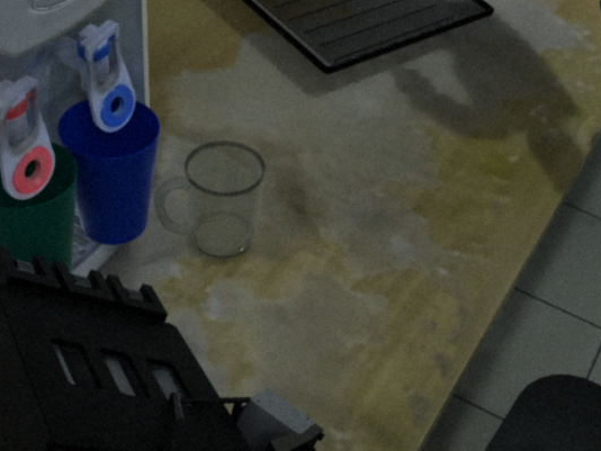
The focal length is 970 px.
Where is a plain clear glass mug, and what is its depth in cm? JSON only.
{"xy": [212, 185], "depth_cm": 89.3}
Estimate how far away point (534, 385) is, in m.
1.257
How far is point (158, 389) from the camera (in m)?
0.446
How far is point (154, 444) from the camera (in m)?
0.402
